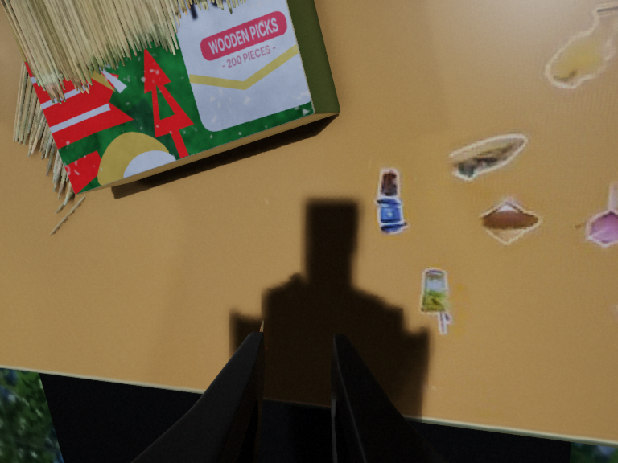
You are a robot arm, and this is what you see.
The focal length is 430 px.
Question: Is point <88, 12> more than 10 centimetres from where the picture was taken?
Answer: yep

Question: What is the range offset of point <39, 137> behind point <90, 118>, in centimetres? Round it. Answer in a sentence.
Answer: Compared with point <90, 118>, point <39, 137> is farther from the lens by 6 centimetres.

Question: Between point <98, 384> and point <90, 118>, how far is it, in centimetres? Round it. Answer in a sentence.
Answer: The vector from point <90, 118> to point <98, 384> has a length of 43 centimetres.

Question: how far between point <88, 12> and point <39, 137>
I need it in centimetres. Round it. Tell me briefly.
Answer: distance from point <88, 12> to point <39, 137> is roughly 11 centimetres

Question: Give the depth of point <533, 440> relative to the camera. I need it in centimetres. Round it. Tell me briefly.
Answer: The camera depth at point <533, 440> is 37 centimetres.

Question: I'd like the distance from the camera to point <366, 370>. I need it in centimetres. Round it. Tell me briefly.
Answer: The camera is separated from point <366, 370> by 8 centimetres.

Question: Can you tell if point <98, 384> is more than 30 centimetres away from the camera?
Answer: yep

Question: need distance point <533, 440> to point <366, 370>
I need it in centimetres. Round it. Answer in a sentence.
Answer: The vector from point <533, 440> to point <366, 370> has a length of 38 centimetres.

